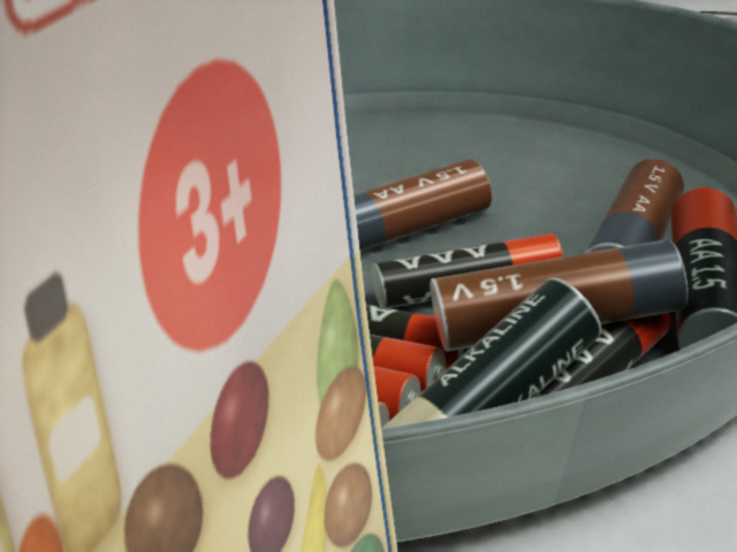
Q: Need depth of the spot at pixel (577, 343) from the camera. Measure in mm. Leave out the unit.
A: 230
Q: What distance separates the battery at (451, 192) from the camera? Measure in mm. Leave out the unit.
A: 316
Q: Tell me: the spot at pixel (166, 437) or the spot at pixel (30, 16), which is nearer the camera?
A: spot at pixel (30, 16)
